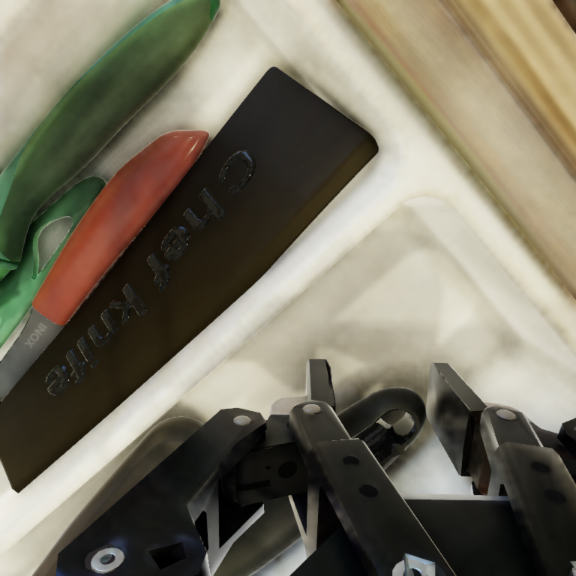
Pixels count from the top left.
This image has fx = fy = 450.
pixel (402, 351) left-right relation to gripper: right
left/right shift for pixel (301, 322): left: 3 cm
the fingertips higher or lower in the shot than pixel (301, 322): lower
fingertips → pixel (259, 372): 4 cm
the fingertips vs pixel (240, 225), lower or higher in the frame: lower
